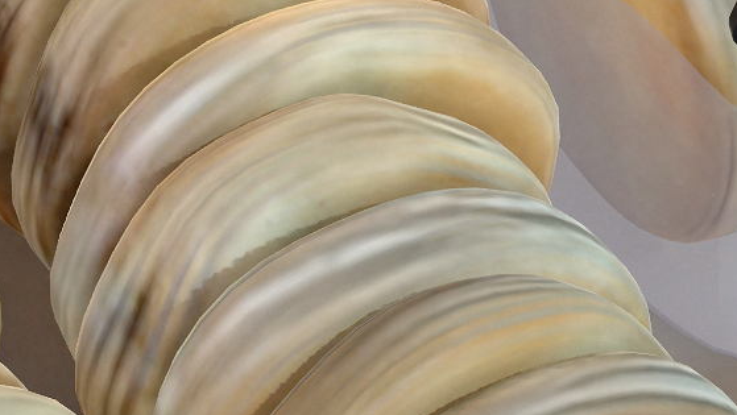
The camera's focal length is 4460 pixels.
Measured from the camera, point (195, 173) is 0.812 m away.
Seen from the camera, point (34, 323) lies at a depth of 0.911 m.
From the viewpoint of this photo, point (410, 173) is 0.815 m away.
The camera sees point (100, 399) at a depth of 0.821 m.
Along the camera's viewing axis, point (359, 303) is 0.784 m out.
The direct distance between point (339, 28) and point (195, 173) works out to 0.043 m.
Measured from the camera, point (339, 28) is 0.833 m away.
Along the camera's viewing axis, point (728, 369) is 0.897 m out.
